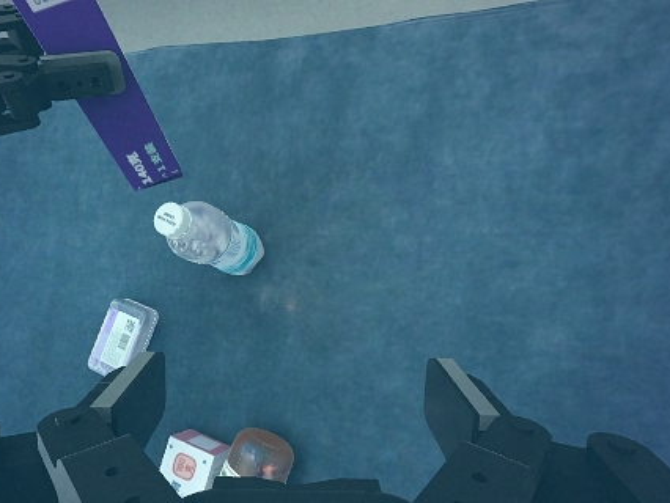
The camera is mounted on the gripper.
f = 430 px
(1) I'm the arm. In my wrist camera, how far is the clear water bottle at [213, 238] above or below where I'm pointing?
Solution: 9 mm up
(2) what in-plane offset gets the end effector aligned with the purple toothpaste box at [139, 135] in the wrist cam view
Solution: 99 mm to the left; 92 mm up
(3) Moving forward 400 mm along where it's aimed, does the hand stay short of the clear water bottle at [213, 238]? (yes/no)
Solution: no
